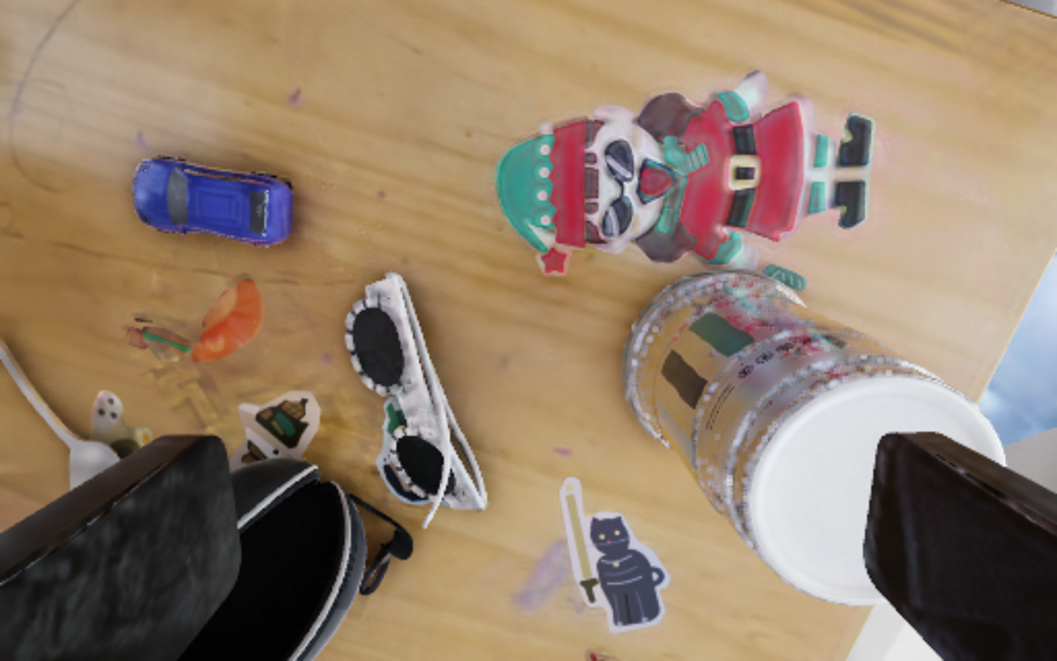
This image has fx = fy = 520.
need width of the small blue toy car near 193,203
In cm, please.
2.8 cm

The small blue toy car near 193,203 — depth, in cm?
22.4 cm

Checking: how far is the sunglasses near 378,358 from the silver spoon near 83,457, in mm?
175 mm

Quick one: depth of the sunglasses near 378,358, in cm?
24.3 cm

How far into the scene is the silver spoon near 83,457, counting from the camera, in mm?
274 mm

